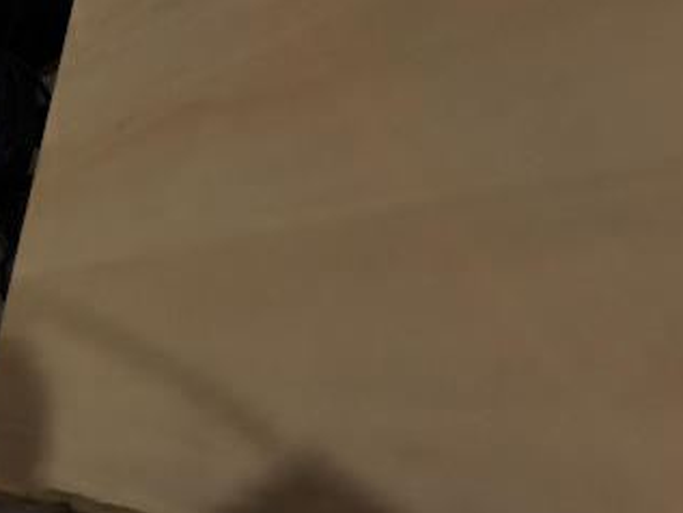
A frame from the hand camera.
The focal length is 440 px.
| camera depth of pixel 434,3 | 18.9 centimetres |
| the cookware at 9,111 depth from viewpoint | 55.6 centimetres |
| measured depth of pixel 602,322 | 13.4 centimetres |
| pixel 57,151 distance from viewpoint | 24.9 centimetres |
